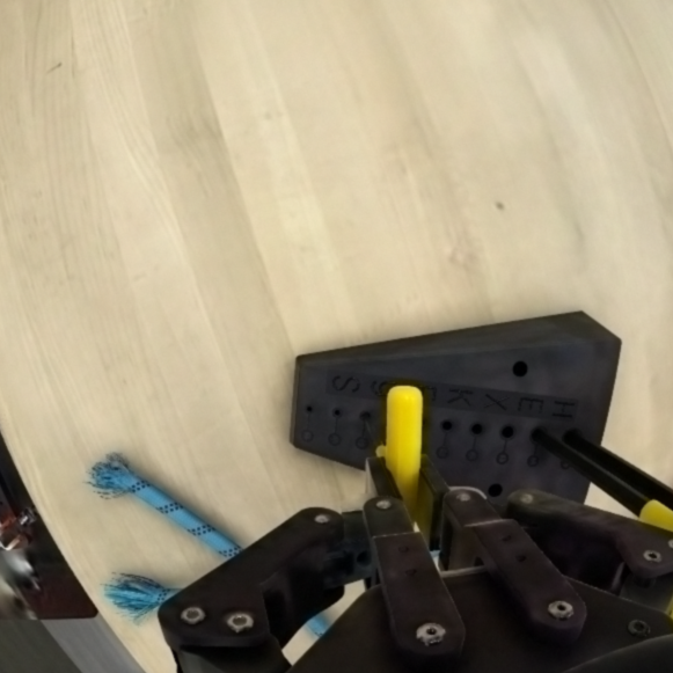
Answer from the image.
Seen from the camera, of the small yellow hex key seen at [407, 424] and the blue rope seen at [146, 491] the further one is the blue rope.
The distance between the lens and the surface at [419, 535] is 92mm.
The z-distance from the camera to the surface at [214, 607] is 72mm.
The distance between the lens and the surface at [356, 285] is 257mm.
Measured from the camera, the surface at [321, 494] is 271mm away.
